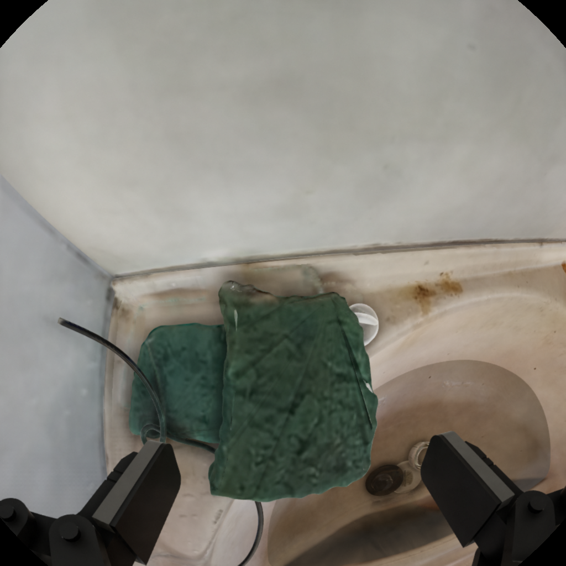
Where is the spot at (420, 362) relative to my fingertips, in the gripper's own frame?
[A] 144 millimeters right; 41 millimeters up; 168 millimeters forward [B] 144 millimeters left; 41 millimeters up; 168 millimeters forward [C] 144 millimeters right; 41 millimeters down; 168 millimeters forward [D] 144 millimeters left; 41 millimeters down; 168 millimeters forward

C

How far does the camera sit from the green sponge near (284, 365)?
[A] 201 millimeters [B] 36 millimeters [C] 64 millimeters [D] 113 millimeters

D

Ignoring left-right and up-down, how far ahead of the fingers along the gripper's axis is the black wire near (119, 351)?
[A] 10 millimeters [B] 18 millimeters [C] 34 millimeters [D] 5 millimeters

C

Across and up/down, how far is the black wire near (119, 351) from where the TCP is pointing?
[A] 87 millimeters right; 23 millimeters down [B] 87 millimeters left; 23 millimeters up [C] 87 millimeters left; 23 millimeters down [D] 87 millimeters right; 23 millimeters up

B

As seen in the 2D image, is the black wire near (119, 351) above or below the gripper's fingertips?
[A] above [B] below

A

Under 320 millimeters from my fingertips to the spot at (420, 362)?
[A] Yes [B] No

A

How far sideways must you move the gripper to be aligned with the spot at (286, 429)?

6 millimeters left

